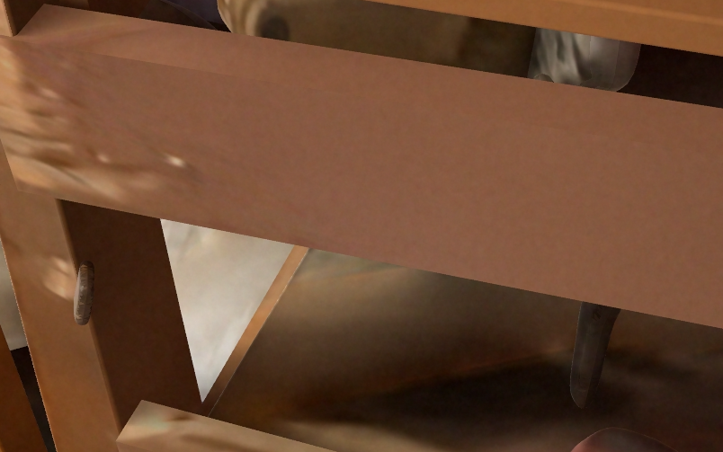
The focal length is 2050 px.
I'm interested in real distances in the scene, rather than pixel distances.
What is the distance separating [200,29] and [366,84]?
0.240 feet

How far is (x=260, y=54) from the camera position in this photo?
71.9 centimetres

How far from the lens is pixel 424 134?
69.4 centimetres

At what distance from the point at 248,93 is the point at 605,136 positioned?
0.13 meters

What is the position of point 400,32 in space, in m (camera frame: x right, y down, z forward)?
(0.019, -0.095, 1.011)

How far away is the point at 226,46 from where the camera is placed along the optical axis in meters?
0.73

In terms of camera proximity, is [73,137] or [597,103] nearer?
[597,103]

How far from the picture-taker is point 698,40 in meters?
0.65

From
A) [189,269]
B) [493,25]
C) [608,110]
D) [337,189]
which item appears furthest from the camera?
[189,269]

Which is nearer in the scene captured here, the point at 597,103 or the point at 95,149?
the point at 597,103

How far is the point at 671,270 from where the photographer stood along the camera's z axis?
692 mm

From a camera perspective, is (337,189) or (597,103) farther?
(337,189)

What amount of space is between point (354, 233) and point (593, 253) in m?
0.09

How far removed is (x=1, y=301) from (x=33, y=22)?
651mm

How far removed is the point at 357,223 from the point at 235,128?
56mm

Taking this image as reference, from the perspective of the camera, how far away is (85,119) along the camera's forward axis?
76.2 cm

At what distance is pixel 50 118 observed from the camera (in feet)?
2.53

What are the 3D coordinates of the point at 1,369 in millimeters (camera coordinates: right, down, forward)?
(-214, 85, 1217)

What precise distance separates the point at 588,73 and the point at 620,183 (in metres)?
0.28

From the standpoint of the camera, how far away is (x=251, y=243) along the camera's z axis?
1.30 meters

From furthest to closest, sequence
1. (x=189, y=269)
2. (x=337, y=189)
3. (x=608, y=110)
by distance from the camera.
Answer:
1. (x=189, y=269)
2. (x=337, y=189)
3. (x=608, y=110)

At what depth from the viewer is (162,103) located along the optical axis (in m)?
0.74

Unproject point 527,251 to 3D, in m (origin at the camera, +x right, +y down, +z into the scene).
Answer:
(0.058, 0.009, 0.714)
